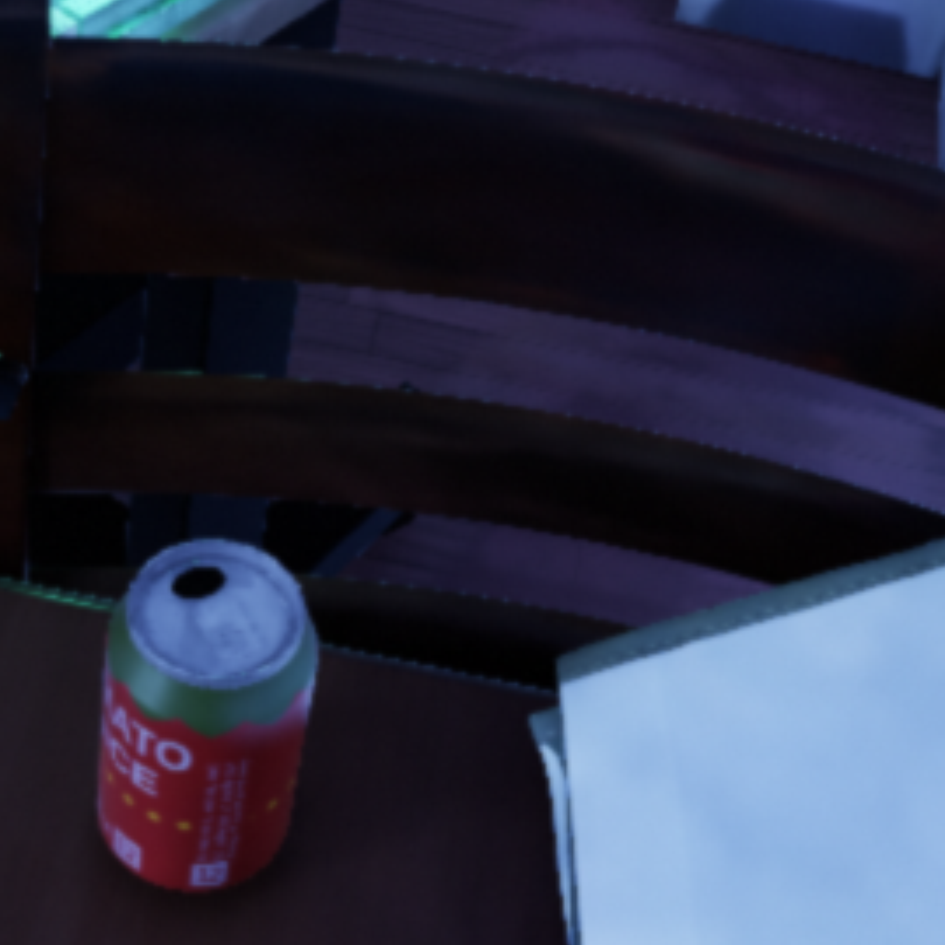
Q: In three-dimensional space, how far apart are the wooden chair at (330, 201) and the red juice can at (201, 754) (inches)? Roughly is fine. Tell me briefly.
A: approx 9 inches
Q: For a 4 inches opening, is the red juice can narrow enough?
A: Yes.
